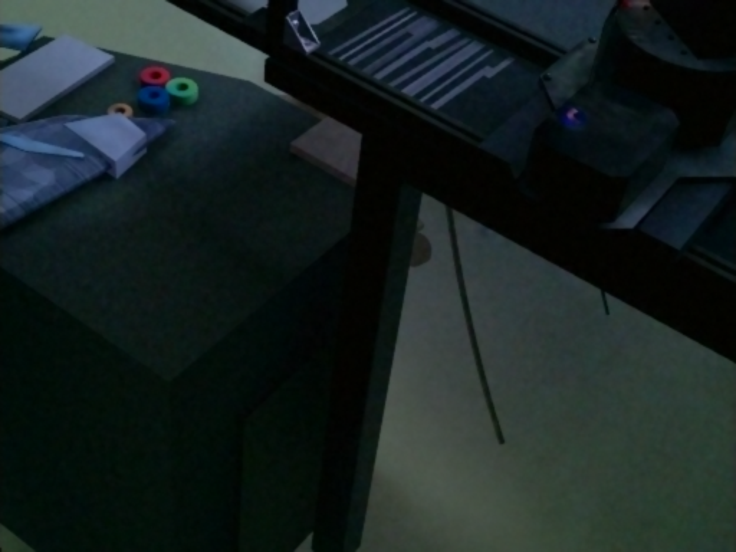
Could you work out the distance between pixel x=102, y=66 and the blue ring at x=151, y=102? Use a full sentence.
The straight-line distance between pixel x=102, y=66 and the blue ring at x=151, y=102 is 0.11 m.
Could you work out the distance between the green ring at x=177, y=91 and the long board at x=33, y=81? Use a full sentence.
The straight-line distance between the green ring at x=177, y=91 and the long board at x=33, y=81 is 0.17 m.
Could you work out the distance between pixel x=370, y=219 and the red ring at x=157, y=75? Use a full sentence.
The straight-line distance between pixel x=370, y=219 and the red ring at x=157, y=75 is 0.39 m.
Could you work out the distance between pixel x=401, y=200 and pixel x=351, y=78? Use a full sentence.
The straight-line distance between pixel x=401, y=200 and pixel x=351, y=78 is 0.14 m.
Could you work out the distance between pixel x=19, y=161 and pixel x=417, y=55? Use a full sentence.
The straight-line distance between pixel x=19, y=161 and pixel x=417, y=55 is 0.44 m.
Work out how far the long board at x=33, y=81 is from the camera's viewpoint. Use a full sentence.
The camera is separated from the long board at x=33, y=81 by 1.36 m.
